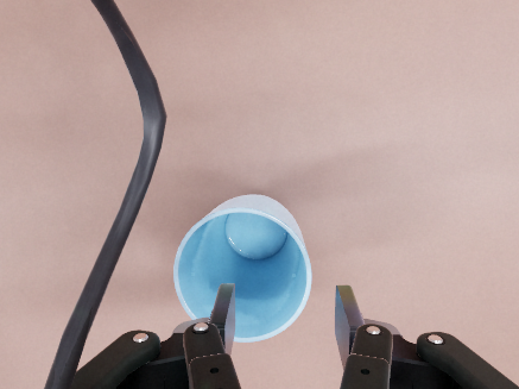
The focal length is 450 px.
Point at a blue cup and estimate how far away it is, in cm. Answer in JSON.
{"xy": [270, 290], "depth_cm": 31.0}
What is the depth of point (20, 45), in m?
0.35
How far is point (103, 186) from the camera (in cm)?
36.1
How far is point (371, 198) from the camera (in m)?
0.36
